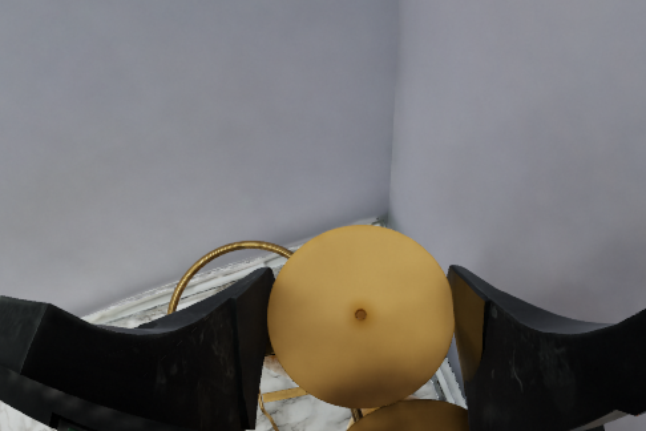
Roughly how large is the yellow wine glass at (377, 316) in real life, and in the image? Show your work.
Real span ≈ 7.5 cm
Edges: (267, 316), (453, 316)
Span in the image = 453 − 267 = 186 px
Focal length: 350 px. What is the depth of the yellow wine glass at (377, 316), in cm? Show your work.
Distance = focal length × real span ÷ span in the image = 350 × 7.5 ÷ 186 = 14.1 cm
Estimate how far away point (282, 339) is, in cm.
13.3
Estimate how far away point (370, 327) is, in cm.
13.7
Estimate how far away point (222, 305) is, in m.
0.102
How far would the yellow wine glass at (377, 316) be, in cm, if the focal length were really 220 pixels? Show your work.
Distance = focal length × real span ÷ span in the image = 220 × 7.5 ÷ 186 = 8.9 cm
